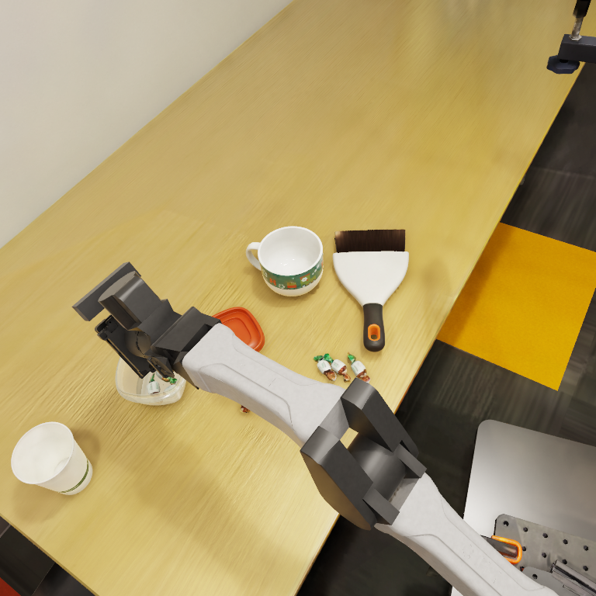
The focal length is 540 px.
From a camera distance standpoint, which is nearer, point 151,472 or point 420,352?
point 151,472

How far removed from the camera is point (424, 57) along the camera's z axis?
1.491 metres

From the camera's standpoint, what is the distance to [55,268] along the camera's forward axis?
112.6cm

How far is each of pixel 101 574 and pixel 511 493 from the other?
0.598 m

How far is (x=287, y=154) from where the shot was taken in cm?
129.0

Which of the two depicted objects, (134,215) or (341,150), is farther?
(341,150)

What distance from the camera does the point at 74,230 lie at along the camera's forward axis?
1.191 meters

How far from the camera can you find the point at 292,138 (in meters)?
1.324

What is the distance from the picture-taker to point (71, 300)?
1072 millimetres

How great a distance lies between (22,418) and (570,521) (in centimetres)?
87.5

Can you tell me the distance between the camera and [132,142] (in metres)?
1.365

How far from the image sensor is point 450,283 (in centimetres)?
102.5

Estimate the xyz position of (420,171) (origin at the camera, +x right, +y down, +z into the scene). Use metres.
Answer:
(0.277, -0.287, 1.218)

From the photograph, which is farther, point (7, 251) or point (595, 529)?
point (7, 251)

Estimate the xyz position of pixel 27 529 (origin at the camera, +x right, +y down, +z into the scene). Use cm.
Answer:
(-40.9, 35.0, 81.3)

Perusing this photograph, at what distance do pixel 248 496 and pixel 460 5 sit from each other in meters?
1.561

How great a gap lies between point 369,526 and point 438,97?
1172 mm
